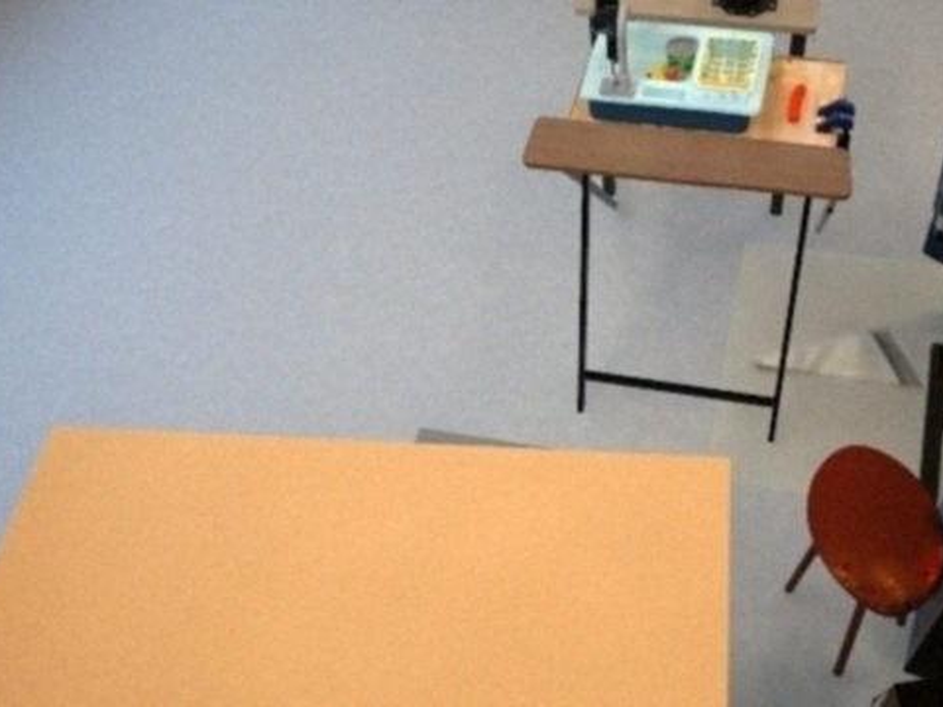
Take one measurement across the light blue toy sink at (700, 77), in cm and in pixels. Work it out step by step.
True size ≈ 39.2 cm
Edges: (587, 67), (766, 84)
Size in pixels = √((766 − 587)² + (84 − 67)²) = 180 px
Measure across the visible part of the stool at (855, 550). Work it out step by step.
True size ≈ 29.4 cm
Edges: (809, 493), (907, 614)
Size in pixels = √((907 − 809)² + (614 − 493)²) = 156 px
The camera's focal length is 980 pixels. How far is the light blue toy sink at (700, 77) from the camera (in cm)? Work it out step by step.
Depth = focal length × true size / size in pixels = 980 × 39.2 / 180 = 213.4 cm
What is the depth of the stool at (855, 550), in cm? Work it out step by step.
Depth = focal length × true size / size in pixels = 980 × 29.4 / 156 = 184.7 cm
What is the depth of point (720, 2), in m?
2.418
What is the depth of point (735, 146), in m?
1.986
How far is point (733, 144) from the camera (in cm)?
198.9
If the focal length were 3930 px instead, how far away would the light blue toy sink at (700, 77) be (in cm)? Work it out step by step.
Depth = focal length × true size / size in pixels = 3930 × 39.2 / 180 = 855.9 cm
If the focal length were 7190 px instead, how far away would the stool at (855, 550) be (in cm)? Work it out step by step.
Depth = focal length × true size / size in pixels = 7190 × 29.4 / 156 = 1355.0 cm
